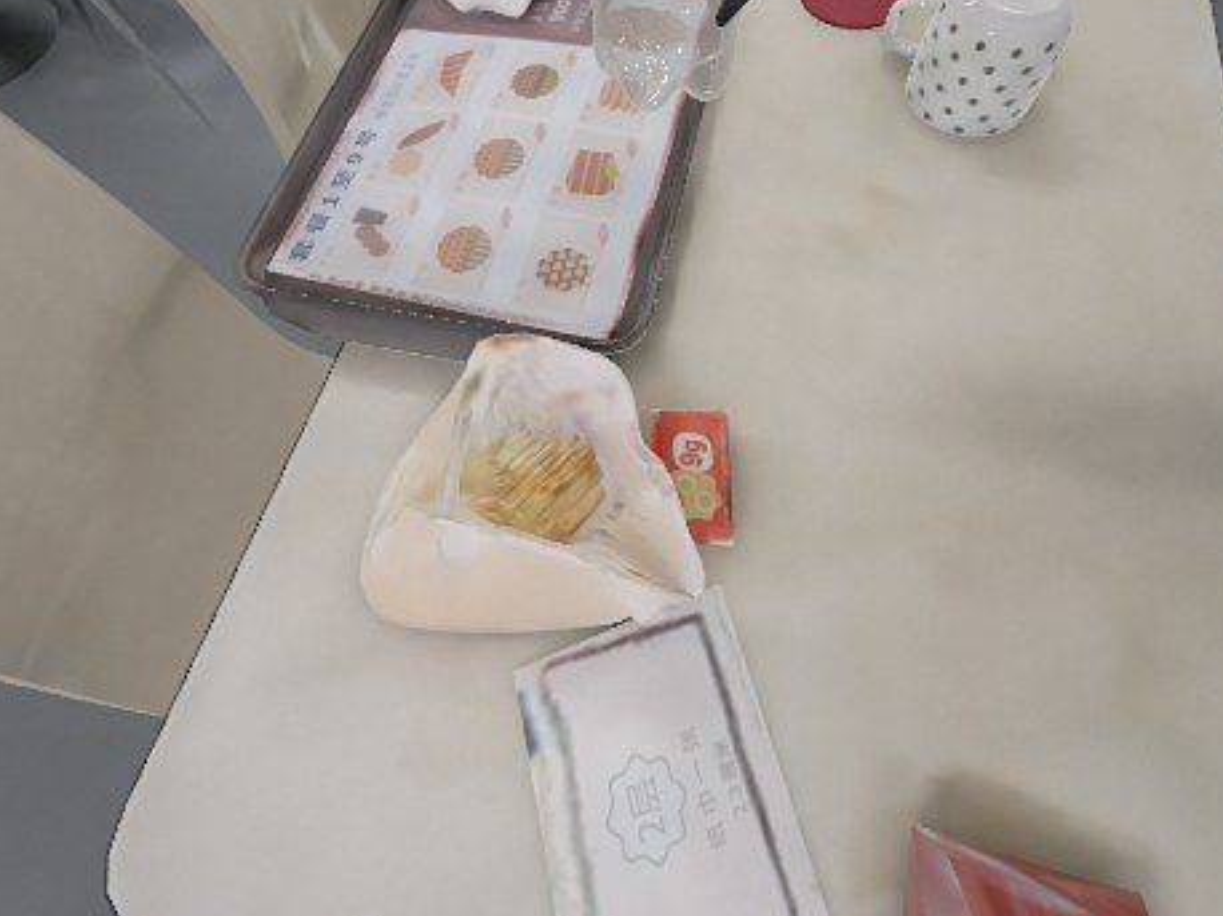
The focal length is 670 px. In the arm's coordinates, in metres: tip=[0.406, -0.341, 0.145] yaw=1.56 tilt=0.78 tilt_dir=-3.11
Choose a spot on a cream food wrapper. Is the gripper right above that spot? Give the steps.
Cream food wrapper: pixel (503, 578)
Spot straight below the gripper: (665, 771)
Error right in the picture ≈ -0.079 m
Error up in the picture ≈ 0.087 m
Picture right, in the arm's axes = (cos(yaw), sin(yaw)) = (cos(1.56), sin(1.56)) = (0.011, 1.000)
Picture up, in the arm's axes = (-sin(yaw), cos(yaw)) = (-1.000, 0.011)
Move = error right × picture right + error up × picture up = -0.079 × (0.011, 1.000) + 0.087 × (-1.000, 0.011) = (-0.088, -0.078) m
New position = tip + move = (0.406, -0.341) + (-0.088, -0.078) = (0.318, -0.419) m
Length of the move = √((-0.088)² + (-0.078)²) = 0.118 m
Lined up (within 0.02 m)? 0.118 ≥ 0.02, so no
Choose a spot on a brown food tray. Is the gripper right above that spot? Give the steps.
Brown food tray: pixel (276, 292)
Spot straight below the gripper: (665, 771)
Error right in the picture ≈ -0.253 m
Error up in the picture ≈ 0.284 m
Picture right, in the arm's axes = (cos(yaw), sin(yaw)) = (cos(1.56), sin(1.56)) = (0.011, 1.000)
Picture up, in the arm's axes = (-sin(yaw), cos(yaw)) = (-1.000, 0.011)
Move = error right × picture right + error up × picture up = -0.253 × (0.011, 1.000) + 0.284 × (-1.000, 0.011) = (-0.287, -0.250) m
New position = tip + move = (0.406, -0.341) + (-0.287, -0.250) = (0.119, -0.591) m
Length of the move = √((-0.287)² + (-0.250)²) = 0.381 m
Lined up (within 0.02 m)? 0.381 ≥ 0.02, so no
